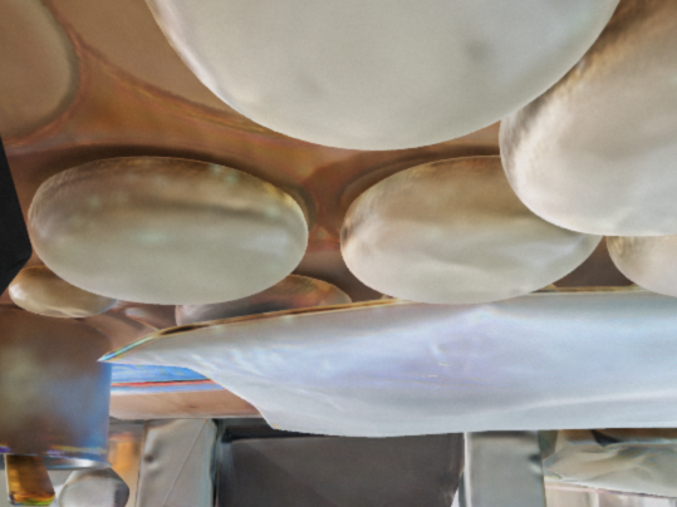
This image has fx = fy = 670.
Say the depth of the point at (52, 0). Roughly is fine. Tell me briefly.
It's roughly 16cm from the lens.
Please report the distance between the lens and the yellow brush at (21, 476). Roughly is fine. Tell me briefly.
It's roughly 35cm from the lens.
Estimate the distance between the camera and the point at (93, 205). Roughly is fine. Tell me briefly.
Approximately 22cm.
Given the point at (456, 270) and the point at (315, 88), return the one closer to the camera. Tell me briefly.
The point at (315, 88) is the nearer one.
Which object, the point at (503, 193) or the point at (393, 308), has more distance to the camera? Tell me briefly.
That's the point at (393, 308).
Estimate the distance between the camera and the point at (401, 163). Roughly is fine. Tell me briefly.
The point at (401, 163) sits about 23cm away.
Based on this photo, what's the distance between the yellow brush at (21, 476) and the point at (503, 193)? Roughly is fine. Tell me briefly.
It comes to 29cm.
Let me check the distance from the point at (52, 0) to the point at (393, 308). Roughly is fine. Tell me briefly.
Estimated: 19cm.
